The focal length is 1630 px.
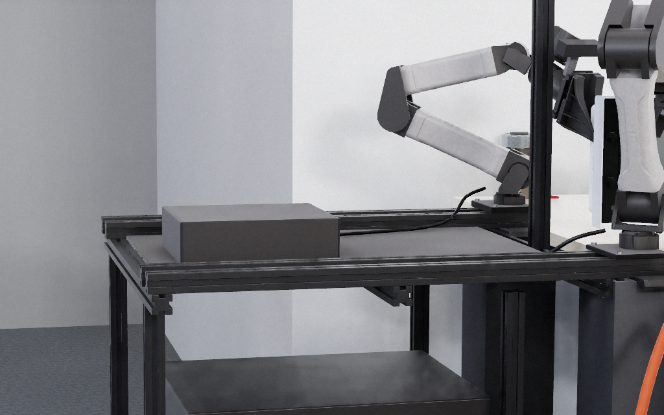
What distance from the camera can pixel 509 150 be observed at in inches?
122.22

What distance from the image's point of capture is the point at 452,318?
3661 mm

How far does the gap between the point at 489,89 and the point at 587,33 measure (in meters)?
0.26

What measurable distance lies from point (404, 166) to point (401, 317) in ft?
1.11

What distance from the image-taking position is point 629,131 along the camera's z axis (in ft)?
8.22

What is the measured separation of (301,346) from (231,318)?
841 mm

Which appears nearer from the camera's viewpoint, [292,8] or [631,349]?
[631,349]

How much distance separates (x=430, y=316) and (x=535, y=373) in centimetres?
55.7

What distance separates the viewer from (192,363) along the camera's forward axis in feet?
9.54

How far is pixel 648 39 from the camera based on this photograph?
7.980 feet

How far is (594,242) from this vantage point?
260.2 cm

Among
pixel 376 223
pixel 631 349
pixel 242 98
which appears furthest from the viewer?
pixel 242 98

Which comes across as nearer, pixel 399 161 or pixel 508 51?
pixel 508 51

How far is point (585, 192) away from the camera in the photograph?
3.69 metres

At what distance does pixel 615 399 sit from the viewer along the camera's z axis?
252.1 cm

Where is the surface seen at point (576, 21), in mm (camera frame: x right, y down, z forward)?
(548, -416, 3644)

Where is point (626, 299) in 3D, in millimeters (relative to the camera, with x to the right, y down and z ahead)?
(452, 142, 2506)

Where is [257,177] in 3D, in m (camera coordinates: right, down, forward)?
(-0.183, -0.074, 3.981)

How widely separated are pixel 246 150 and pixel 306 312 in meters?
0.68

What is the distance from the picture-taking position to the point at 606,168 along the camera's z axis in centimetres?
295.0

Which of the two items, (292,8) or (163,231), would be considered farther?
(292,8)

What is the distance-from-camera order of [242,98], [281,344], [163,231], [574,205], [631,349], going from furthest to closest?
[242,98] → [281,344] → [574,205] → [163,231] → [631,349]

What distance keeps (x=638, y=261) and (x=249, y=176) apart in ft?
5.62
